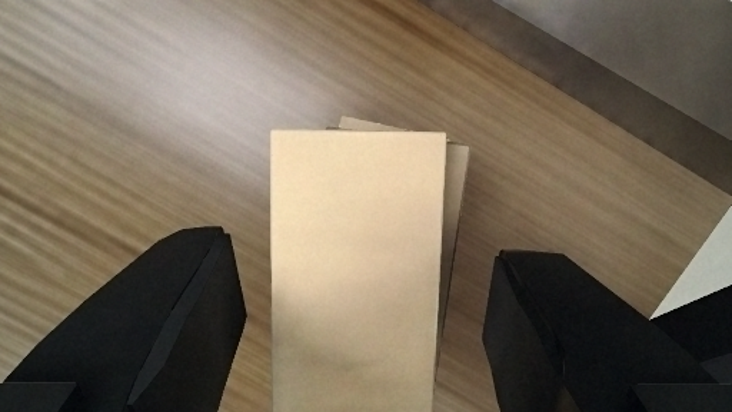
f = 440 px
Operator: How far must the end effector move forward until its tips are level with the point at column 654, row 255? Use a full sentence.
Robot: The fingertips would draw level with the point at column 654, row 255 after a forward move of 4.3 cm.
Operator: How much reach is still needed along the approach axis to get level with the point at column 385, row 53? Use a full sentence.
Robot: The point at column 385, row 53 lies ahead of the gripper tips, along the gripper axis, by 6.5 cm.
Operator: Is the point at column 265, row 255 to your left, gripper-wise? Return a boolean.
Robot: true
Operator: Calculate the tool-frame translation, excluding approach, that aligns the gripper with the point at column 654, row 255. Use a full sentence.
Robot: The in-plane displacement from the gripper axis to the point at column 654, row 255 amounts to 8.9 cm right and 2.6 cm down.
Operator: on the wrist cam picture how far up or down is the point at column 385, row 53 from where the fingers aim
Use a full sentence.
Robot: In the gripper frame, the vertical correction needed to align with the point at column 385, row 53 is 2.9 cm up.
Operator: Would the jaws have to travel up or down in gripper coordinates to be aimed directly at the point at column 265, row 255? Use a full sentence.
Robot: For pointing at the point at column 265, row 255, the required vertical shift in the gripper's frame is down.
